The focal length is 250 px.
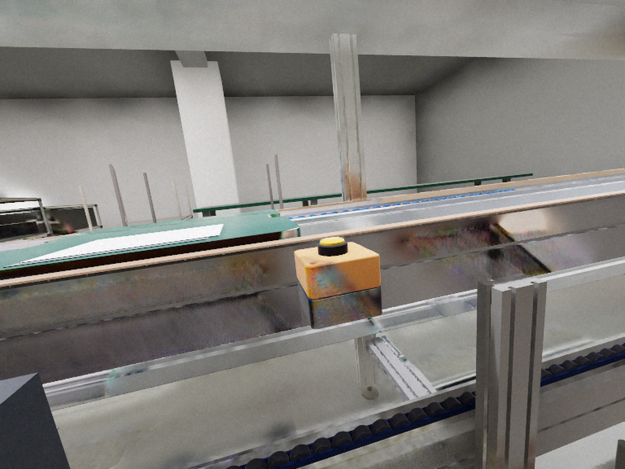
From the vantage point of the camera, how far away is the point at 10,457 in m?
0.137

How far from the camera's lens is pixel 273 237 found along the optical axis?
12.44 inches

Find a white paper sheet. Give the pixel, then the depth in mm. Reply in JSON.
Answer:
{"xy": [73, 251], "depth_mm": 324}

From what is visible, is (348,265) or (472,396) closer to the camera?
(348,265)

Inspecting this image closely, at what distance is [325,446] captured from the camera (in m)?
0.424

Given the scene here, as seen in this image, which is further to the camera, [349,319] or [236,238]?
[236,238]

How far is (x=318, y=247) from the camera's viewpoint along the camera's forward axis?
0.817 feet

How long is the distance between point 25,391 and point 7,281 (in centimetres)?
17.5

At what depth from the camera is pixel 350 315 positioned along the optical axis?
232mm

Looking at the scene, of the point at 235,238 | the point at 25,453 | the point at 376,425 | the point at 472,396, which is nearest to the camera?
the point at 25,453

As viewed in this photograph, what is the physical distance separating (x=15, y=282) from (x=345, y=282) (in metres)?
0.326

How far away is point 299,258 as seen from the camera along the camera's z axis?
24.6 cm

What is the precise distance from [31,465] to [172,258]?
17.0cm

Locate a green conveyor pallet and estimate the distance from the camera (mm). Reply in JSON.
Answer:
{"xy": [269, 232], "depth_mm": 319}

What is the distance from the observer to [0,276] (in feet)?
0.847

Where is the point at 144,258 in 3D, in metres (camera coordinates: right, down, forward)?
(-0.194, 0.028, 0.286)

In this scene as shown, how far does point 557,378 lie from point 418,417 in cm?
32.8

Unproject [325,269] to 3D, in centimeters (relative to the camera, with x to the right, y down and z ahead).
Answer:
(1.1, 3.1, 21.9)

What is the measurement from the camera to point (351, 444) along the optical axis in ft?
1.414

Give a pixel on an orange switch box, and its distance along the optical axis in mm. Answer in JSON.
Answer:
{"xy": [322, 277], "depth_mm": 219}
